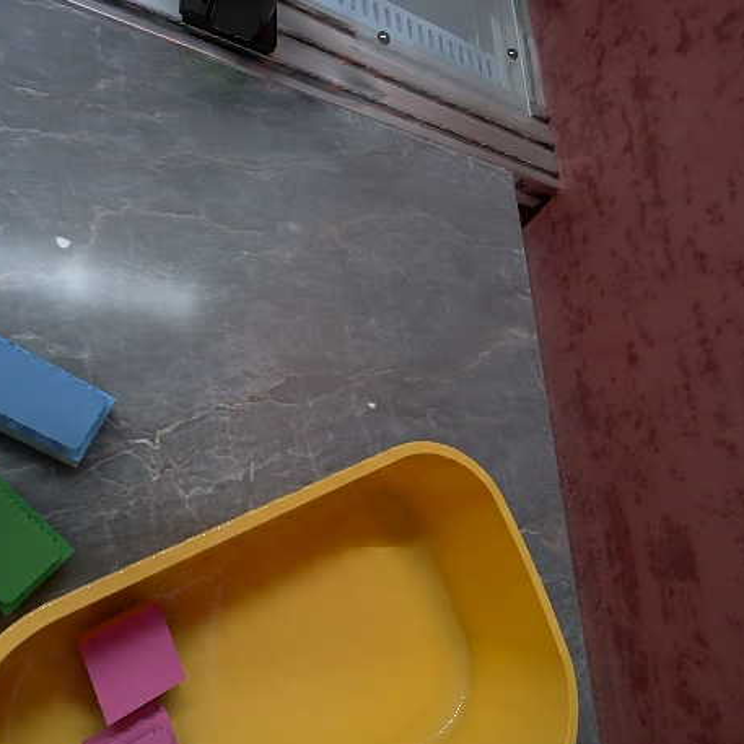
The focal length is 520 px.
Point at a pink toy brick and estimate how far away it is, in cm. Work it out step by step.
Pixel: (152, 663)
Edge pixels: (110, 618), (150, 699)
Size in the image = √((150 - 110)² + (699 - 618)²) = 90 px
Real size ≈ 3.5 cm
Depth = focal length × real size / size in the image = 520 × 3.5 / 90 = 20.2 cm
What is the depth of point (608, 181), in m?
0.423
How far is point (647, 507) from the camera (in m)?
0.368
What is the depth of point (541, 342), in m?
0.465
